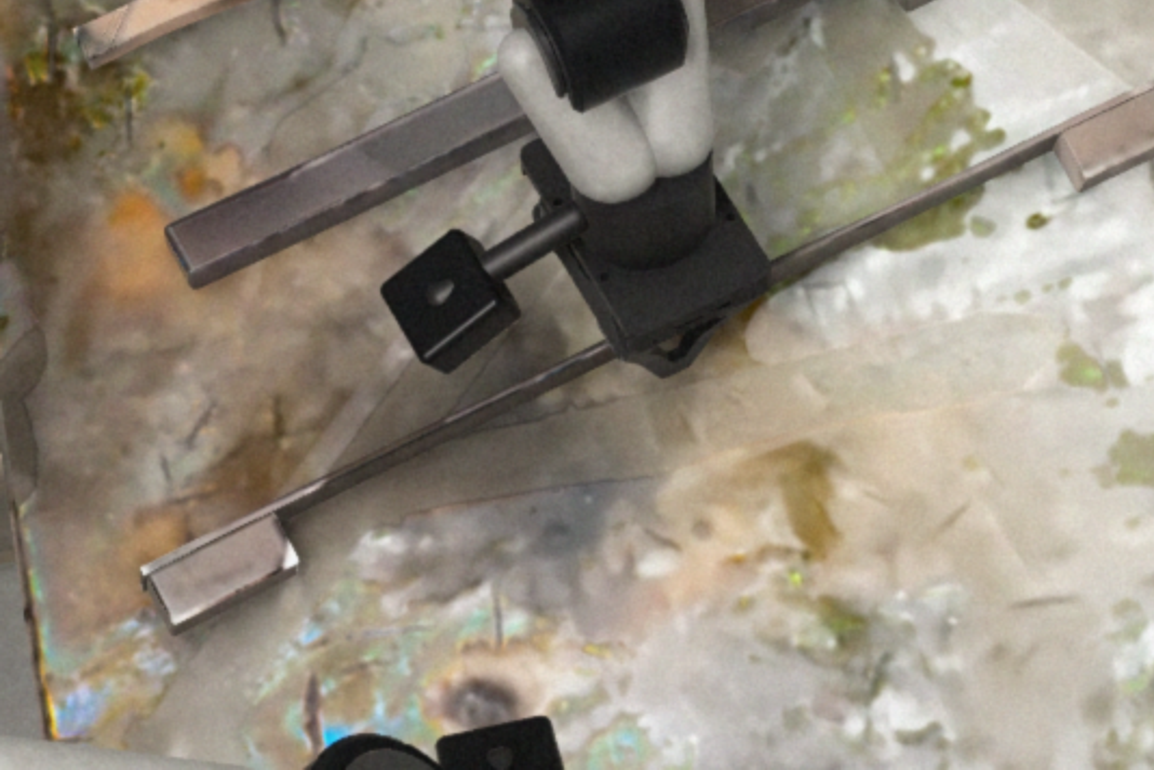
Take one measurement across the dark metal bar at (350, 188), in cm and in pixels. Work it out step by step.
Actual span ~ 3.0 cm
Edges: (332, 148), (362, 213)
Span in pixels = sqrt((362 - 332)**2 + (213 - 148)**2) = 72 px
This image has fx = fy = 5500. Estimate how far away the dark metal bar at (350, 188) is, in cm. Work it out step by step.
Distance from the camera = focal length * actual span / span in pixels = 5500 * 3.0 / 72 = 229.2 cm
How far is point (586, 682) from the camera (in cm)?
221.5
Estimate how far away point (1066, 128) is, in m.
2.328
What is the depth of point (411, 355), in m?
2.300
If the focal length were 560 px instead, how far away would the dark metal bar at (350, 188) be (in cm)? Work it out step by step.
Distance from the camera = focal length * actual span / span in pixels = 560 * 3.0 / 72 = 23.3 cm
